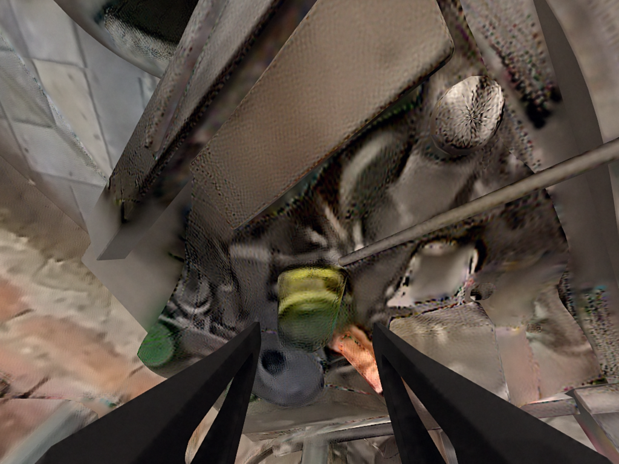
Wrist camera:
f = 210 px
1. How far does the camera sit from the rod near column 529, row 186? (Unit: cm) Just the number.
7.1
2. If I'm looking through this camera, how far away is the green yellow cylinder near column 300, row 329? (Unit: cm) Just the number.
11.0
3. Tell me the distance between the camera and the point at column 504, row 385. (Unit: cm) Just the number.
10.0
